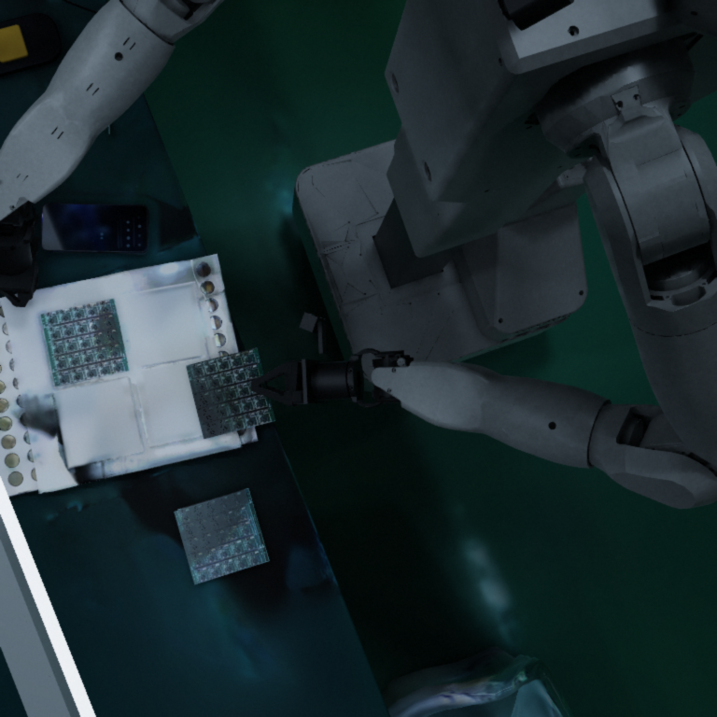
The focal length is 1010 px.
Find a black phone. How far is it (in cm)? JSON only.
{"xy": [63, 222], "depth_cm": 157.0}
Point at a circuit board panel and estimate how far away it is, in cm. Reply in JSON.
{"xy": [239, 408], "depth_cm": 154.7}
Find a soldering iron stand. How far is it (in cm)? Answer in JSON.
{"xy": [32, 48], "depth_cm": 159.6}
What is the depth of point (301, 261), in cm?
240.5
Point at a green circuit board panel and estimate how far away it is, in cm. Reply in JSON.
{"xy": [80, 358], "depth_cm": 154.0}
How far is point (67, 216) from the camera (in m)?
1.572
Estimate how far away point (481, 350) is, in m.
2.168
